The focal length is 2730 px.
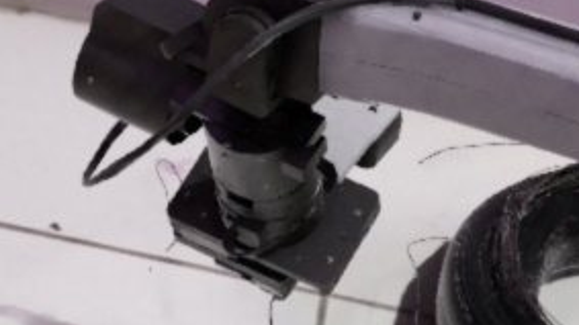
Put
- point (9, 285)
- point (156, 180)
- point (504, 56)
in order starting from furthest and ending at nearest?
point (156, 180)
point (9, 285)
point (504, 56)

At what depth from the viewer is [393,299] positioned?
176.7 centimetres

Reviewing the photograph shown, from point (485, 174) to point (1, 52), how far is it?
0.348 m

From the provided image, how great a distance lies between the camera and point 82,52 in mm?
1418

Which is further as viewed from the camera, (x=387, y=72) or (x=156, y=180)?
(x=156, y=180)

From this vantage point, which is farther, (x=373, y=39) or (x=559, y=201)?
(x=559, y=201)

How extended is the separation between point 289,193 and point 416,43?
148 mm

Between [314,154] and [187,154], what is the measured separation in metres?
0.474

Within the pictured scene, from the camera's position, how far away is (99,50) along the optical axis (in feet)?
4.642

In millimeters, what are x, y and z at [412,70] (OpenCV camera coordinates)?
(59, -45, 1320)

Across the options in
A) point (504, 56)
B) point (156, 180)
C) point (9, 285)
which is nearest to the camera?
point (504, 56)

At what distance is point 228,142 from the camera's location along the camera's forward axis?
1385mm

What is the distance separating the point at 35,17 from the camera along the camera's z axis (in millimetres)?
1944

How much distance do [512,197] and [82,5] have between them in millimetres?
367

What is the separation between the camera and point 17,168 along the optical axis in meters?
1.800

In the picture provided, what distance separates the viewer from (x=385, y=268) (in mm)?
1791

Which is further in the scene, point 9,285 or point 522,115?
point 9,285

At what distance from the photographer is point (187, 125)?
55.83 inches

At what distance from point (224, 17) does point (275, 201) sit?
0.417ft

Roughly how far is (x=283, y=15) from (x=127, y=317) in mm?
418

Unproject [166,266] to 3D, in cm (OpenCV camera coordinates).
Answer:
(-7.9, 6.7, 174.8)

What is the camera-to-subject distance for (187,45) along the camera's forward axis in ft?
4.482

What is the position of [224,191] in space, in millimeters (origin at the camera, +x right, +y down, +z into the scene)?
(-34, 15, 1435)
